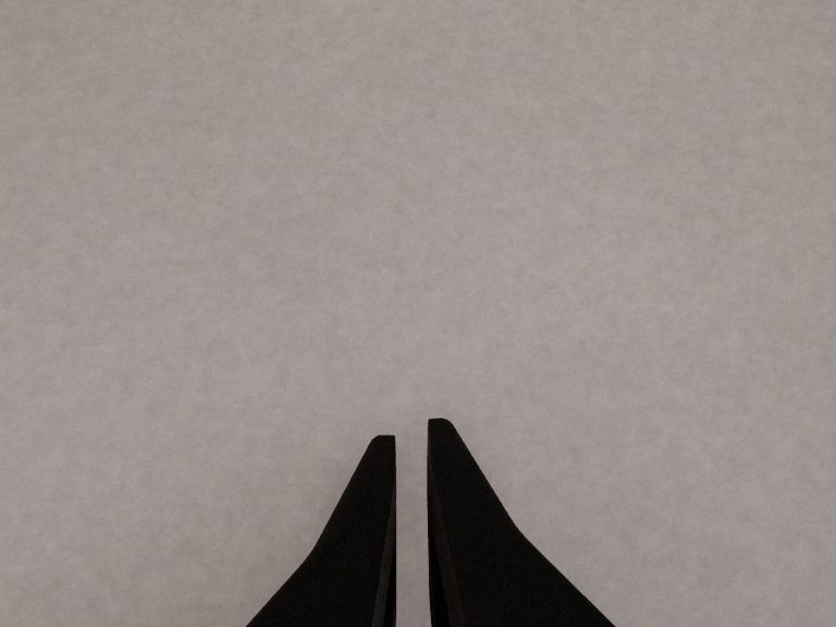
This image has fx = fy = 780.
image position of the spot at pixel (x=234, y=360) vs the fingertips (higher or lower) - higher
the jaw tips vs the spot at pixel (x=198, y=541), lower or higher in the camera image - higher
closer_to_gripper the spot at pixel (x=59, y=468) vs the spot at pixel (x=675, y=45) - the spot at pixel (x=59, y=468)
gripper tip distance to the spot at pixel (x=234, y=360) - 4.6 cm
